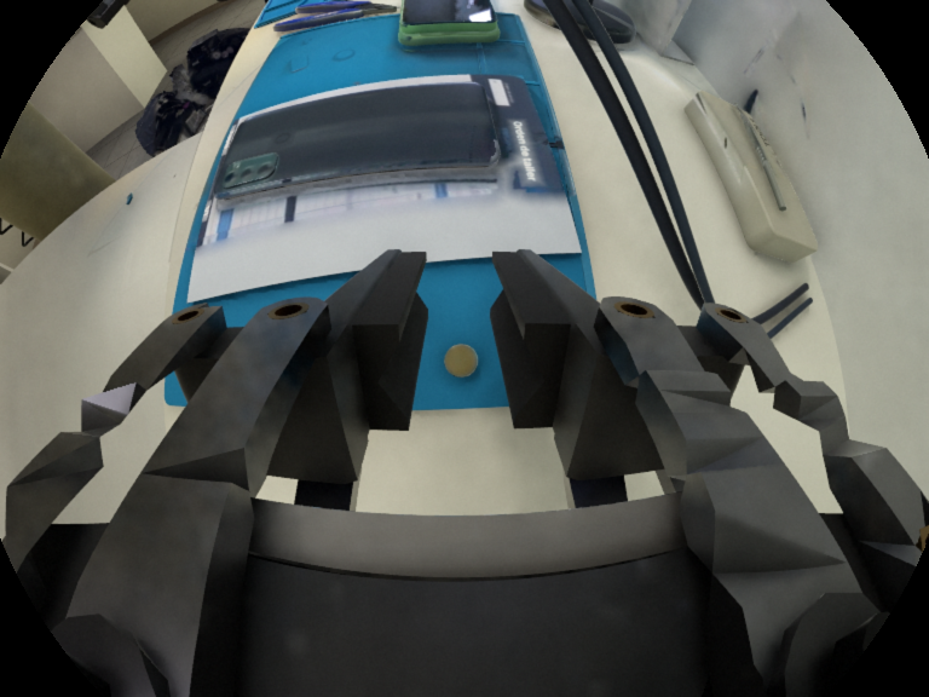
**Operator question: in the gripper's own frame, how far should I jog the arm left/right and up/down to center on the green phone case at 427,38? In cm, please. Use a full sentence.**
To line the gripper up with the green phone case at 427,38 in its own frame, it should move 2.3 centimeters to the left and 15.4 centimeters up.

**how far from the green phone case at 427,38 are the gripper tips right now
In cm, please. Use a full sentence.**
From the end effector fingertips to the green phone case at 427,38 it is 23.7 centimeters.

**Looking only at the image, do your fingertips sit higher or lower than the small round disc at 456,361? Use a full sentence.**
In the image, the fingertips appear higher than the small round disc at 456,361.

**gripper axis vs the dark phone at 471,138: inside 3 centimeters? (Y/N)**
N

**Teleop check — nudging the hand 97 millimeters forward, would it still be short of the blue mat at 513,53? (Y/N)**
Y

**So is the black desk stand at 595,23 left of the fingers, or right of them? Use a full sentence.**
To line up with the black desk stand at 595,23, the gripper must shift right.

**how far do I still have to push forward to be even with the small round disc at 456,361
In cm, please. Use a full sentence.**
The axial distance from the jaws to the small round disc at 456,361 is 2.6 centimeters.

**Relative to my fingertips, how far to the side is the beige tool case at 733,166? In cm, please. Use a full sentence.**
The side-to-side move that centers the gripper on the beige tool case at 733,166 is 19.2 centimeters to the right.

